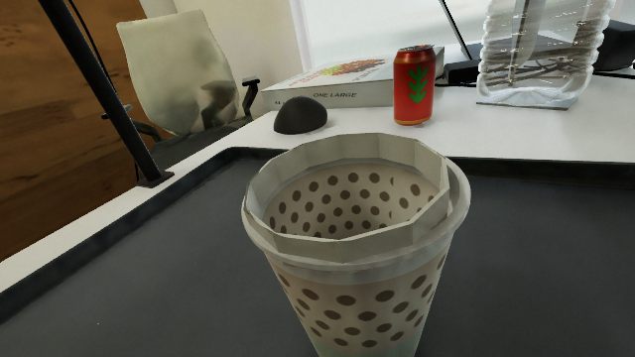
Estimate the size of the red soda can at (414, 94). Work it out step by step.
Real span ≈ 13.2 cm
Edge pixels: (414, 45), (414, 124)
Span in the image = 124 - 45 = 79 px
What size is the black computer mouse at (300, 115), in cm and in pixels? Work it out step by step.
Real span ≈ 10.7 cm
Edge pixels: (277, 115), (327, 115)
Span in the image = 327 - 277 = 50 px
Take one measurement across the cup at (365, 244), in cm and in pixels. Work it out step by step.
Real span ≈ 6.3 cm
Edge pixels: (254, 244), (450, 244)
Span in the image = 450 - 254 = 196 px
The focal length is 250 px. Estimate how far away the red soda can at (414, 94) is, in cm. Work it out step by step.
Distance from the camera = focal length × real span / span in the image = 250 × 13.2 / 79 = 41.8 cm
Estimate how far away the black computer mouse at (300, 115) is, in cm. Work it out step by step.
Distance from the camera = focal length × real span / span in the image = 250 × 10.7 / 50 = 53.5 cm
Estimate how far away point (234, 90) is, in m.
1.41
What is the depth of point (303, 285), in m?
0.08
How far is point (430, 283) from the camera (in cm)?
8.9
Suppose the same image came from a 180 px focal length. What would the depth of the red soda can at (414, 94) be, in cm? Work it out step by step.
Distance from the camera = focal length × real span / span in the image = 180 × 13.2 / 79 = 30.1 cm
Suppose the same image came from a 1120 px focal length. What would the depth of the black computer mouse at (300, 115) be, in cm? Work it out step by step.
Distance from the camera = focal length × real span / span in the image = 1120 × 10.7 / 50 = 239.7 cm
